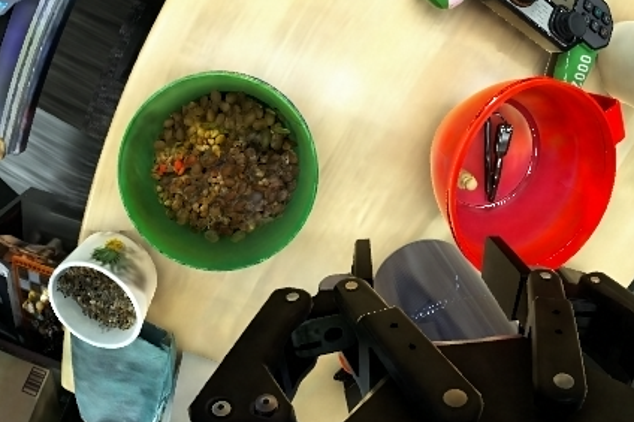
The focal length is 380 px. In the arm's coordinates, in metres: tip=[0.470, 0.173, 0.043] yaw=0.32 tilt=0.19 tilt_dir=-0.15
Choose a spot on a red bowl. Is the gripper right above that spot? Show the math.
Red bowl: at (570, 129)
Going straight down, the gripper lands at: (368, 166)
Offset right in the picture ≈ 0.152 m
Offset up in the picture ≈ 0.036 m
Picture right, in the arm's axes = (cos(yaw), sin(yaw)) = (cos(0.32), sin(0.32)) = (0.949, 0.315)
Picture up, in the arm's axes = (-sin(yaw), cos(yaw)) = (-0.315, 0.949)
Move = offset right · picture right + offset up · picture up = 0.152 · (0.949, 0.315) + 0.036 · (-0.315, 0.949) = (0.133, 0.082) m
Target = tip + move = (0.470, 0.173) + (0.133, 0.082) = (0.603, 0.255) m
Length of the move = √(0.133² + 0.082²) = 0.156 m
Lined up (within 0.02 m)? 0.156 ≥ 0.02, so no
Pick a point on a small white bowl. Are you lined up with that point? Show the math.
Small white bowl: at (99, 250)
Going straight down, the gripper lands at: (368, 166)
Offset right in the picture ≈ -0.206 m
Offset up in the picture ≈ -0.028 m
Picture right, in the arm's axes = (cos(yaw), sin(yaw)) = (cos(0.32), sin(0.32)) = (0.949, 0.315)
Picture up, in the arm's axes = (-sin(yaw), cos(yaw)) = (-0.315, 0.949)
Move = offset right · picture right + offset up · picture up = -0.206 · (0.949, 0.315) + (-0.028) · (-0.315, 0.949) = (-0.187, -0.091) m
Target = tip + move = (0.470, 0.173) + (-0.187, -0.091) = (0.283, 0.082) m
Length of the move = √((-0.187)² + (-0.091)²) = 0.208 m
Lined up (within 0.02 m)? 0.208 ≥ 0.02, so no
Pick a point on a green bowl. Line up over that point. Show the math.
Green bowl: at (250, 253)
Going straight down, the gripper lands at: (368, 166)
Offset right in the picture ≈ -0.088 m
Offset up in the picture ≈ -0.032 m
Picture right, in the arm's axes = (cos(yaw), sin(yaw)) = (cos(0.32), sin(0.32)) = (0.949, 0.315)
Picture up, in the arm's axes = (-sin(yaw), cos(yaw)) = (-0.315, 0.949)
Move = offset right · picture right + offset up · picture up = -0.088 · (0.949, 0.315) + (-0.032) · (-0.315, 0.949) = (-0.073, -0.058) m
Target = tip + move = (0.470, 0.173) + (-0.073, -0.058) = (0.397, 0.115) m
Length of the move = √((-0.073)² + (-0.058)²) = 0.093 m
Lined up before moving (within 0.02 m)? 0.093 ≥ 0.02, so no
